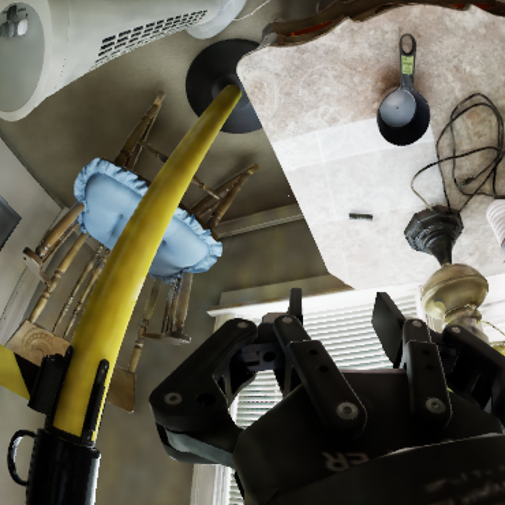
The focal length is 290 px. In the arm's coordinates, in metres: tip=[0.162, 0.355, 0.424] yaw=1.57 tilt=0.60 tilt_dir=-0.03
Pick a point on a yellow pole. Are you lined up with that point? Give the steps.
Yellow pole: pixel (118, 287)
Spot straight below the gripper: (321, 93)
Offset right in the image ≈ -0.242 m
Offset up in the image ≈ -0.137 m
Image right, in the arm's axes = (cos(yaw), sin(yaw)) = (cos(1.57), sin(1.57)) = (0.001, 1.000)
Image up, in the arm's axes = (-sin(yaw), cos(yaw)) = (-1.000, 0.001)
Move = offset right × image right + offset up × image up = -0.242 × (0.001, 1.000) + (-0.137) × (-1.000, 0.001) = (0.137, -0.242) m
Target = tip + move = (0.162, 0.355) + (0.137, -0.242) = (0.299, 0.113) m
Length of the move = √(0.137² + (-0.242)²) = 0.278 m
Lined up (within 0.02 m)? 0.278 ≥ 0.02, so no
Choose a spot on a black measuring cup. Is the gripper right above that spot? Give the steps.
Black measuring cup: pixel (400, 113)
Spot straight below the gripper: (321, 93)
Offset right in the image ≈ 0.126 m
Offset up in the image ≈ -0.014 m
Image right, in the arm's axes = (cos(yaw), sin(yaw)) = (cos(1.57), sin(1.57)) = (0.001, 1.000)
Image up, in the arm's axes = (-sin(yaw), cos(yaw)) = (-1.000, 0.001)
Move = offset right × image right + offset up × image up = 0.126 × (0.001, 1.000) + (-0.014) × (-1.000, 0.001) = (0.014, 0.126) m
Target = tip + move = (0.162, 0.355) + (0.014, 0.126) = (0.176, 0.481) m
Length of the move = √(0.014² + 0.126²) = 0.127 m
Lined up (within 0.02 m)? 0.127 ≥ 0.02, so no
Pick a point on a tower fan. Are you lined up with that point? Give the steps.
Tower fan: pixel (97, 12)
Spot straight below the gripper: (321, 93)
Offset right in the image ≈ -0.279 m
Offset up in the image ≈ 0.159 m
Image right, in the arm's axes = (cos(yaw), sin(yaw)) = (cos(1.57), sin(1.57)) = (0.001, 1.000)
Image up, in the arm's axes = (-sin(yaw), cos(yaw)) = (-1.000, 0.001)
Move = offset right × image right + offset up × image up = -0.279 × (0.001, 1.000) + 0.159 × (-1.000, 0.001) = (-0.159, -0.279) m
Target = tip + move = (0.162, 0.355) + (-0.159, -0.279) = (0.003, 0.076) m
Length of the move = √((-0.159)² + (-0.279)²) = 0.321 m
Lined up (within 0.02 m)? 0.321 ≥ 0.02, so no
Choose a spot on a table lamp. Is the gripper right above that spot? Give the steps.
Table lamp: pixel (459, 284)
Spot straight below the gripper: (321, 93)
Offset right in the image ≈ 0.253 m
Offset up in the image ≈ -0.199 m
Image right, in the arm's axes = (cos(yaw), sin(yaw)) = (cos(1.57), sin(1.57)) = (0.001, 1.000)
Image up, in the arm's axes = (-sin(yaw), cos(yaw)) = (-1.000, 0.001)
Move = offset right × image right + offset up × image up = 0.253 × (0.001, 1.000) + (-0.199) × (-1.000, 0.001) = (0.199, 0.253) m
Target = tip + move = (0.162, 0.355) + (0.199, 0.253) = (0.361, 0.608) m
Length of the move = √(0.199² + 0.253²) = 0.322 m
Lined up (within 0.02 m)? 0.322 ≥ 0.02, so no
